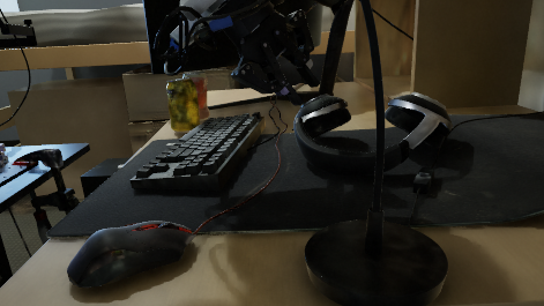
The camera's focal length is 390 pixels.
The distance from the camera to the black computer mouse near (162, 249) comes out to 37 cm.
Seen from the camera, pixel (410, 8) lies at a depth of 138 cm.
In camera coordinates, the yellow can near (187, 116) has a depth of 86 cm.
